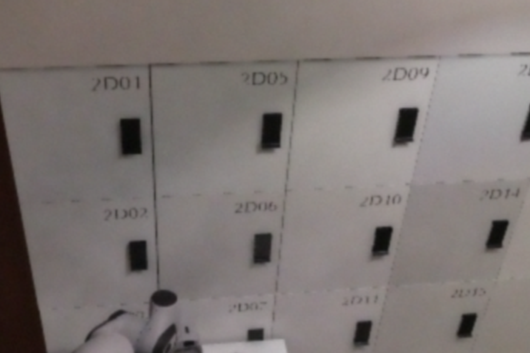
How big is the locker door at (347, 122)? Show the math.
Actual size ~ 38.2 cm
Edges: (291, 122), (424, 122)
Size in the image = 424 - 291 = 133 px
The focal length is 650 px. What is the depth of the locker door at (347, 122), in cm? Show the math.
Depth = focal length * actual size / size in the image = 650 * 38.2 / 133 = 186.7 cm
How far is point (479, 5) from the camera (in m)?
1.620
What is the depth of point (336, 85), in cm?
171.9
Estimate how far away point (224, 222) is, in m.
1.933
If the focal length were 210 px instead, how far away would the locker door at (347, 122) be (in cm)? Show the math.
Depth = focal length * actual size / size in the image = 210 * 38.2 / 133 = 60.3 cm
